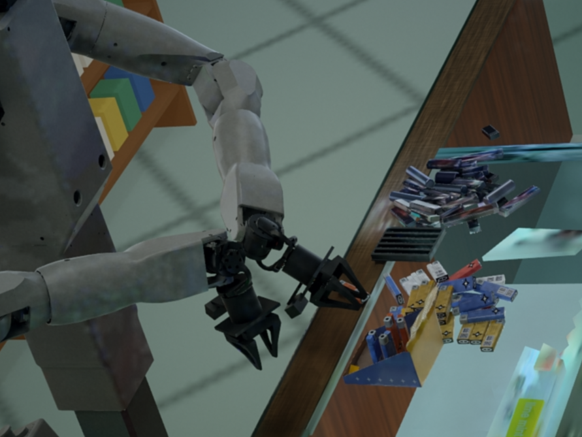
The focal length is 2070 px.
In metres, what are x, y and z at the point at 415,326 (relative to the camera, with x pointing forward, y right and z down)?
(3.569, 0.214, 0.186)

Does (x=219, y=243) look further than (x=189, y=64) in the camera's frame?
No

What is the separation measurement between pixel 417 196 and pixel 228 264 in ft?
2.401

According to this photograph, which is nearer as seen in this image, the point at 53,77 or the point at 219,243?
the point at 219,243

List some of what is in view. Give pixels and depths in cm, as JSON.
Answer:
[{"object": "black slotted tray", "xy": [418, 245], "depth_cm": 397.3}]

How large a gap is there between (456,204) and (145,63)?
66.3 cm

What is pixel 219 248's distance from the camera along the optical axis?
11.356ft

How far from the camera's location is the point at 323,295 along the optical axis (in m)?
3.684

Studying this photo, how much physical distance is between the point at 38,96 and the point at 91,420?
778 mm

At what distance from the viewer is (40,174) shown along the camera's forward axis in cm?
376.8

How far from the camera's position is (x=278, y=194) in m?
3.759

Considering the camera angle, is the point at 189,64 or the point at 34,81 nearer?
the point at 34,81

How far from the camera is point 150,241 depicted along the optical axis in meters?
3.477

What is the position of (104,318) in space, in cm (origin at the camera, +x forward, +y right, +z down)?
(401.7, -36.2, 19.4)

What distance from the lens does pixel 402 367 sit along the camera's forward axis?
3.606 meters

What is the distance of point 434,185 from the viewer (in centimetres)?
412.3

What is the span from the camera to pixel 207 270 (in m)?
3.514

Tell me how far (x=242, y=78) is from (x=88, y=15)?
1.044 feet
